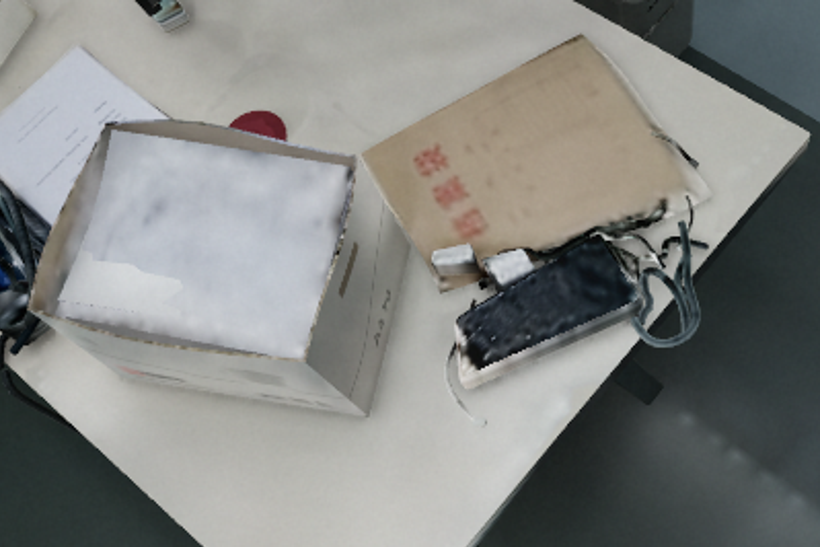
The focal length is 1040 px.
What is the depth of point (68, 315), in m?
1.139
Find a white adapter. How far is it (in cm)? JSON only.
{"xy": [512, 262], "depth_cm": 126.4}
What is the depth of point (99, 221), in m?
1.172
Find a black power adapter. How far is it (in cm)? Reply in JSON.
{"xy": [555, 295], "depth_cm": 122.9}
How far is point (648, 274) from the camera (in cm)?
124.1
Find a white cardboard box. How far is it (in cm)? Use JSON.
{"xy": [352, 342], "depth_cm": 115.9}
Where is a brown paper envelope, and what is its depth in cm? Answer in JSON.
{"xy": [543, 138], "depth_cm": 135.2}
